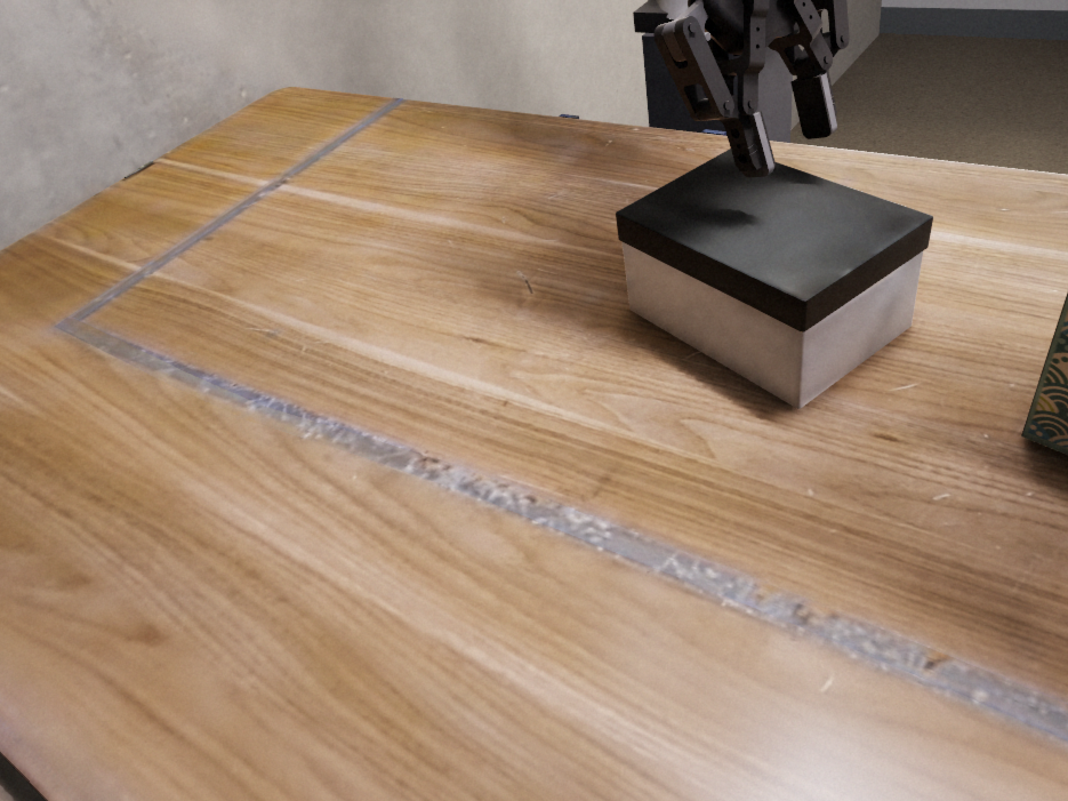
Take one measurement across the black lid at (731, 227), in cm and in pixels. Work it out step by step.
Physical span ≈ 16.7 cm
Opposite edges: (643, 197), (881, 278)
Apparent span = √((881 − 643)² + (278 − 197)²) = 251 px
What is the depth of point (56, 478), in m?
0.600
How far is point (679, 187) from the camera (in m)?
0.576
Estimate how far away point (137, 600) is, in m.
0.500
